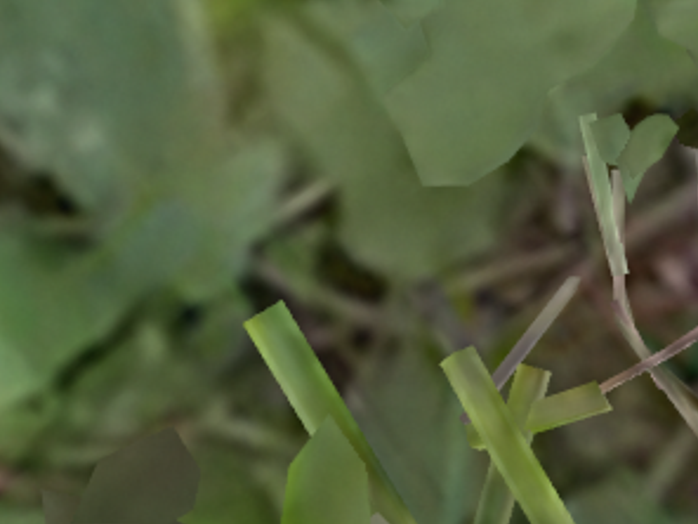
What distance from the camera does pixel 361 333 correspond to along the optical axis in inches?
13.60

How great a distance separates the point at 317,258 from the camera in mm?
338

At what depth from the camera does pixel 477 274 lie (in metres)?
0.350

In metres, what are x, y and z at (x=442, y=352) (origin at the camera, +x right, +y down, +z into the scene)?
(0.020, 0.020, 0.350)

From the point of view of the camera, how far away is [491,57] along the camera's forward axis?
29.2 centimetres

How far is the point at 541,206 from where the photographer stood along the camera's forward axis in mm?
346

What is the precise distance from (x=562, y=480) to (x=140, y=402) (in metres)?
0.094

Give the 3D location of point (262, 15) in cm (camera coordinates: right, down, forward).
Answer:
(-1.7, -4.9, 31.6)

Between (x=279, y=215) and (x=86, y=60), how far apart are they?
0.053 meters

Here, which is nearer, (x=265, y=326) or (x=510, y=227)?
(x=265, y=326)

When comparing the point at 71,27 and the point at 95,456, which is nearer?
the point at 71,27

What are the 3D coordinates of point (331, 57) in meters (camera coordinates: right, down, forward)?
(-0.004, -0.042, 0.322)

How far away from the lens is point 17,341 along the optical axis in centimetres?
31.8

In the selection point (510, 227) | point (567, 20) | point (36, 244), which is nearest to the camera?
point (567, 20)

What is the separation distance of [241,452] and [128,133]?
7.3cm

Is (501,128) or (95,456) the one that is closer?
(501,128)

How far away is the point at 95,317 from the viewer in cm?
32.2

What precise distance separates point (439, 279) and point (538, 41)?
0.074m

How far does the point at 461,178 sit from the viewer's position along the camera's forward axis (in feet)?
0.969

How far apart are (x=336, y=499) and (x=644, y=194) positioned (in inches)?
3.93

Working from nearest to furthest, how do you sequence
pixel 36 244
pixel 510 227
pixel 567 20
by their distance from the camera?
pixel 567 20, pixel 36 244, pixel 510 227

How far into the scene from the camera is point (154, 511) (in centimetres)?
14.4

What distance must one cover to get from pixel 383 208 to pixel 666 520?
3.60 inches
